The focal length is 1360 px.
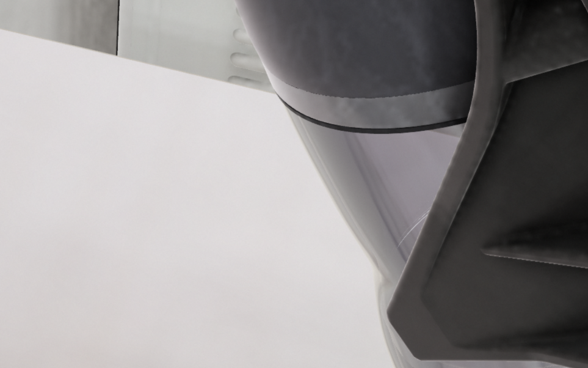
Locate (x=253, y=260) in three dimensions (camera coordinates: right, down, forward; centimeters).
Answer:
(-1.2, 2.3, 41.1)

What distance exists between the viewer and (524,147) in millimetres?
199

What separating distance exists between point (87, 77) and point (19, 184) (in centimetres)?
5.3

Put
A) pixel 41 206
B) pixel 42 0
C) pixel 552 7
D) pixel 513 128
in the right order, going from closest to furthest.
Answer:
pixel 552 7, pixel 513 128, pixel 41 206, pixel 42 0

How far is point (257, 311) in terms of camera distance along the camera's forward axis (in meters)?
0.40

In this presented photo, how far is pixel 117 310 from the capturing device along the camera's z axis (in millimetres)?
392

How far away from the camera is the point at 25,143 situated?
43.2 cm

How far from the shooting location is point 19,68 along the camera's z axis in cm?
45.5

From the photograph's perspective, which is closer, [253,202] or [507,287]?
[507,287]

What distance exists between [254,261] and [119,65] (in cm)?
9.4

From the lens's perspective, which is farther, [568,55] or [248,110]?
[248,110]

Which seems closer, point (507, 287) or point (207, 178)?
point (507, 287)

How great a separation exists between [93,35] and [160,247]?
30.3 cm

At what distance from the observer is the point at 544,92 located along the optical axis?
19.0cm

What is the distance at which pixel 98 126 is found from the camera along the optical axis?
44.1 cm

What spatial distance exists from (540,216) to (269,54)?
51mm

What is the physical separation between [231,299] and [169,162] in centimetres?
5.7

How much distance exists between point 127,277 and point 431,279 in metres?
0.19

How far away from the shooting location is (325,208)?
430 millimetres

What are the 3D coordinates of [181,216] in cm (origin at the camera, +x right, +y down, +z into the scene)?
(-3.4, 1.0, 42.0)

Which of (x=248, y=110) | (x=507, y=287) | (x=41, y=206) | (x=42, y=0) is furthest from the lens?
(x=42, y=0)

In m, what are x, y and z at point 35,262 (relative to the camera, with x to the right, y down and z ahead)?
(-0.075, 0.023, 0.400)

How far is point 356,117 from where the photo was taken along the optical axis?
8.49 inches
